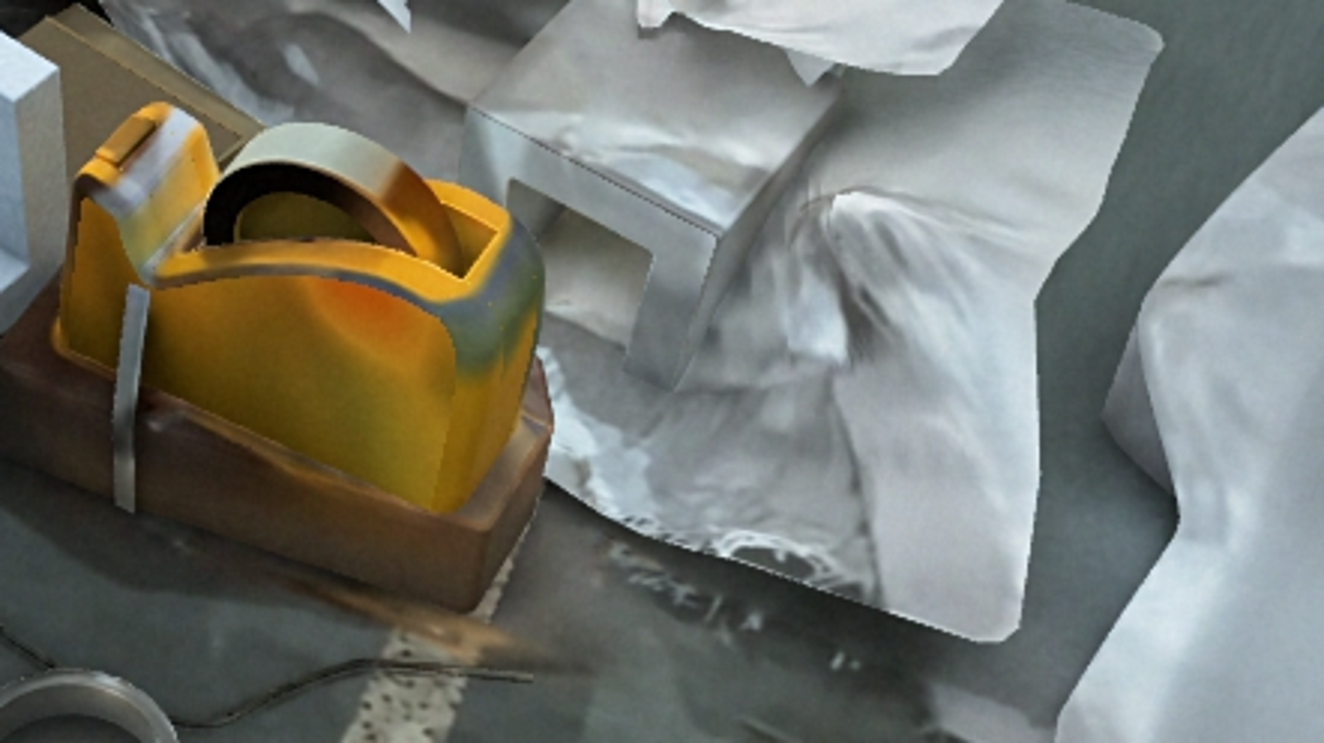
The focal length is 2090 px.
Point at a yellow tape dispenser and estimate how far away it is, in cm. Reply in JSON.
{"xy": [429, 408], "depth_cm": 82.6}
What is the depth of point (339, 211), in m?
0.81
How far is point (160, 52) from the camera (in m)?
1.08
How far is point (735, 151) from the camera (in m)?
0.93
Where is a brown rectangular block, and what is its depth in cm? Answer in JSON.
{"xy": [163, 432], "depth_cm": 88.8}
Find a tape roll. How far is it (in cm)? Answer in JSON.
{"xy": [372, 202], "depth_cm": 78.6}
